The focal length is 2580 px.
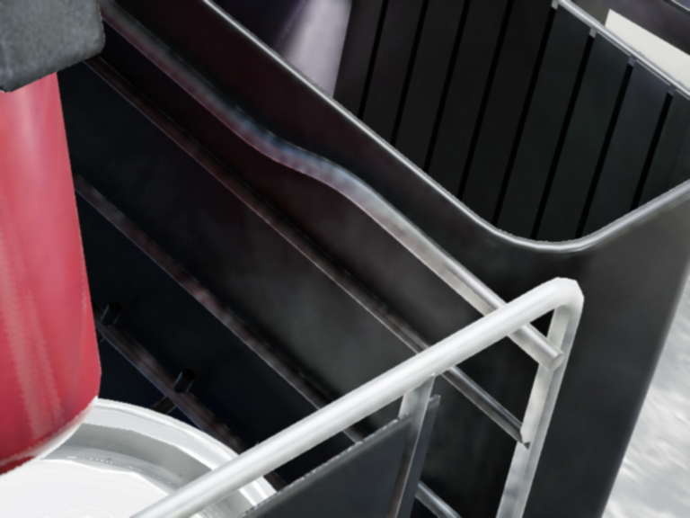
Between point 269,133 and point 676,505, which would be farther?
point 676,505

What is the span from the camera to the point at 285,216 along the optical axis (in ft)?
1.560

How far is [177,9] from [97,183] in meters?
0.058

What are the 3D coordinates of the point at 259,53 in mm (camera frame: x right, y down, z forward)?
(-15, -37, 461)

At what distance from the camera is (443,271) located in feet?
1.437

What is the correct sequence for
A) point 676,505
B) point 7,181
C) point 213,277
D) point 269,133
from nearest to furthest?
point 7,181 < point 269,133 < point 213,277 < point 676,505

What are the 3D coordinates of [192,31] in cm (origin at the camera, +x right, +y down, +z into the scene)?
(-2.8, -4.2, 47.4)

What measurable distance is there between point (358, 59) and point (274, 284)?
6.9 cm

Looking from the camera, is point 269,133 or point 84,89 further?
point 84,89

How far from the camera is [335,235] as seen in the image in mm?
466

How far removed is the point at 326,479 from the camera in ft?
1.298

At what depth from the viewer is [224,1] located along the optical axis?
497 millimetres

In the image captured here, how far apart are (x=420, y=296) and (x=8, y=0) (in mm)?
104

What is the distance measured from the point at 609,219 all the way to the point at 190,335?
87mm

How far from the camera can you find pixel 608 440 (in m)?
0.496

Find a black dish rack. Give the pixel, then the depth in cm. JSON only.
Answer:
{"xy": [378, 486], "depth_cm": 41.1}

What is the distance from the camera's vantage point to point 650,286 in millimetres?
465

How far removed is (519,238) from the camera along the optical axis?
17.10 inches
